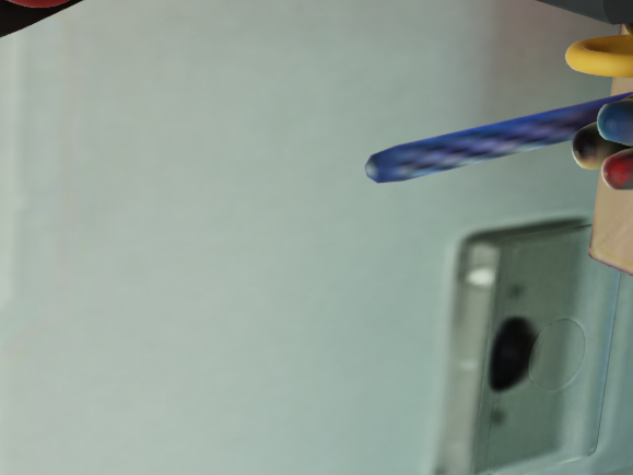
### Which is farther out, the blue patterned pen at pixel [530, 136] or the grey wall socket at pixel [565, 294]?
the grey wall socket

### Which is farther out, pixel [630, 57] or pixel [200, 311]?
pixel [200, 311]

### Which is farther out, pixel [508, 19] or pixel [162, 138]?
pixel [508, 19]

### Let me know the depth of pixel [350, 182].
approximately 0.557 m

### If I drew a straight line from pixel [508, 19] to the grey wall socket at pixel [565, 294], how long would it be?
approximately 0.134 m

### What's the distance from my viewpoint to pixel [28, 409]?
approximately 0.501 m

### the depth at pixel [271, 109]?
approximately 0.524 m

